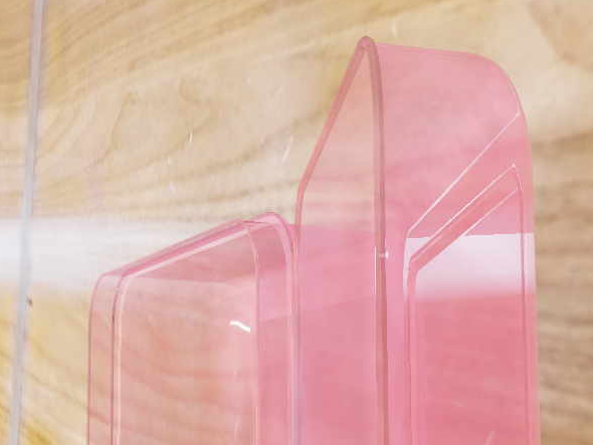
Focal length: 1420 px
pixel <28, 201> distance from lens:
68.4 cm
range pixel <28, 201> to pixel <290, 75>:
32.1 cm
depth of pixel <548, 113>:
27.0 cm
